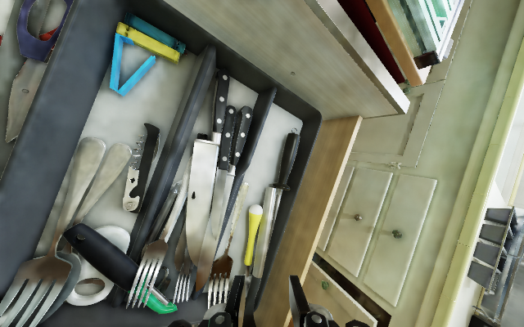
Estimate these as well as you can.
Horizontally, the serving spoon at (115, 154) is offset from the gripper to the left.
Aligning the TCP with the chef knife at (204, 156) requires a shift to the left.
To point right at the black handled utensil at (92, 244), I need to shift twenty-one centimetres to the left and one centimetre up.
The sharpening steel at (286, 170) is located twenty centimetres from the end effector's fingertips.
Measured left/right from the fingertips, the serving fork at (50, 264) sits twenty-five centimetres to the left.
